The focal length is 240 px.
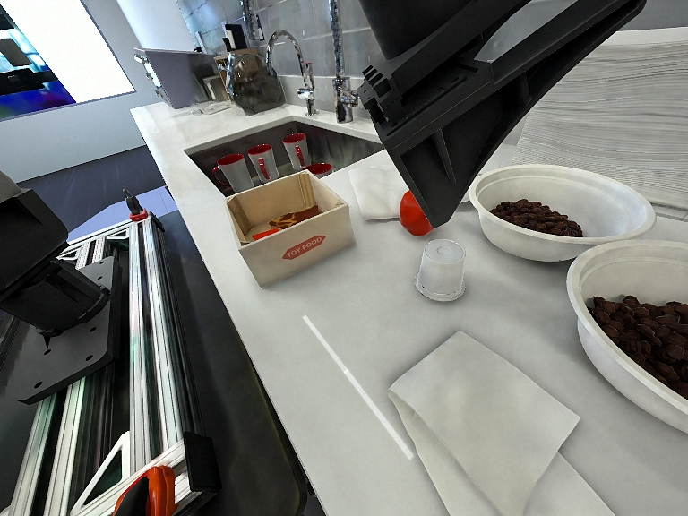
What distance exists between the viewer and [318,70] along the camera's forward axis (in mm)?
831

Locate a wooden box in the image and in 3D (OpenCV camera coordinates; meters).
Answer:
(278, 195), at (-0.101, -0.095, 0.363)

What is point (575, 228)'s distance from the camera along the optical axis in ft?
0.89

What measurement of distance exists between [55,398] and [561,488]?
15.84 inches

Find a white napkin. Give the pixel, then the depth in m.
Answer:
(503, 432), 0.153 m

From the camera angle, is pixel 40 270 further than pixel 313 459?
Yes

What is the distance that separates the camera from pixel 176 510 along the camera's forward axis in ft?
0.53

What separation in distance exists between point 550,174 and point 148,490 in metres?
0.48

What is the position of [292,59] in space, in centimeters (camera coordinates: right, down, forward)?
(-19.9, -76.5, 91.5)

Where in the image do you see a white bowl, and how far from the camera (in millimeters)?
(623, 275), 199 millimeters

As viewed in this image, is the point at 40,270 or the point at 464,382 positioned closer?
the point at 464,382

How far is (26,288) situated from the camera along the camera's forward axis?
23.2 cm

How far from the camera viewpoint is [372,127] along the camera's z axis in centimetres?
67.5

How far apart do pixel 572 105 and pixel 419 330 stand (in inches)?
13.76

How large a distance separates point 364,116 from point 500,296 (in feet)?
2.35

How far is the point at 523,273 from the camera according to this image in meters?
0.25

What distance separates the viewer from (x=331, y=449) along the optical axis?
0.543ft

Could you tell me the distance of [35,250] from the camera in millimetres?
218

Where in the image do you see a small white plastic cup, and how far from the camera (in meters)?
(450,280), 0.221 meters

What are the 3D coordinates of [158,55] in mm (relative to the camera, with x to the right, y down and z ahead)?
(-968, -1057, 1236)

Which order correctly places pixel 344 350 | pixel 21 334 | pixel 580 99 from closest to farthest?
1. pixel 344 350
2. pixel 580 99
3. pixel 21 334
